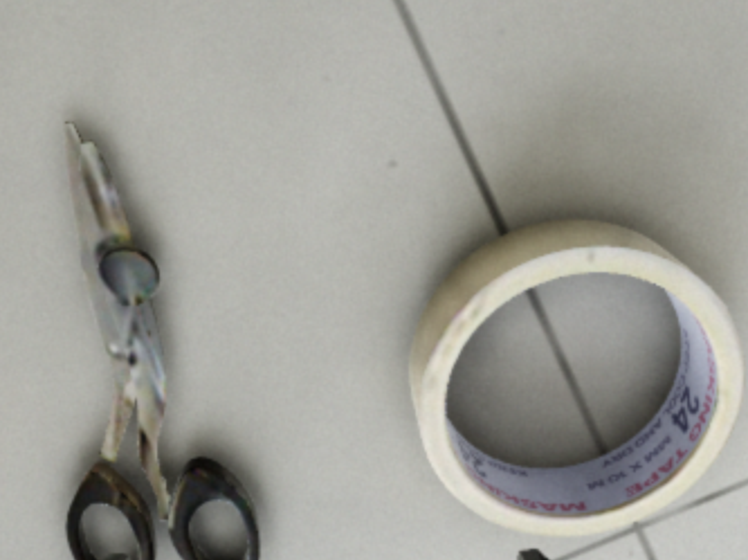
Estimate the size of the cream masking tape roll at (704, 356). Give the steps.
True span: about 9.0 cm
Edge pixels: (455, 494), (684, 265)
Apparent span = sqrt((684 - 455)^2 + (494 - 265)^2) = 324 px
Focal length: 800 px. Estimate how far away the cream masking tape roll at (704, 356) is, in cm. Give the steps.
Distance = focal length * true span / apparent span = 800 * 9.0 / 324 = 22.2 cm
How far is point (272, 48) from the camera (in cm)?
21.2
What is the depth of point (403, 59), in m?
0.214
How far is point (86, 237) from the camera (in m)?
0.224
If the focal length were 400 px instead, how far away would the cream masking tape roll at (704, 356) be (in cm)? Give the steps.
Distance = focal length * true span / apparent span = 400 * 9.0 / 324 = 11.1 cm
